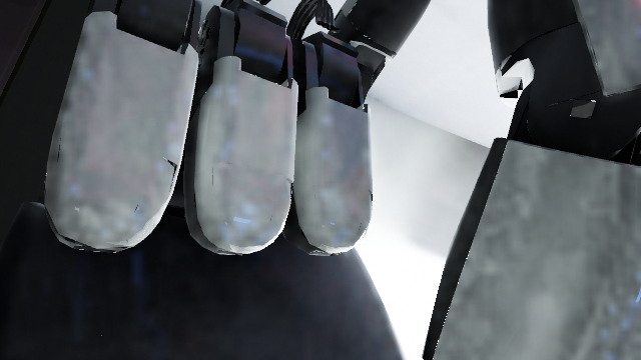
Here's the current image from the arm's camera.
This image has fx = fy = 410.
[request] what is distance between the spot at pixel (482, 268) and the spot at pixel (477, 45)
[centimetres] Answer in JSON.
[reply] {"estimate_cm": 24.5}
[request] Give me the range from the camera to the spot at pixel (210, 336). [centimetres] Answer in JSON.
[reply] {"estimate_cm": 7.8}
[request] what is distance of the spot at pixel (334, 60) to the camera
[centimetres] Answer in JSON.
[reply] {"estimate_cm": 9.1}
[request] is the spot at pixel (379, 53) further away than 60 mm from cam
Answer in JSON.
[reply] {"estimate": true}
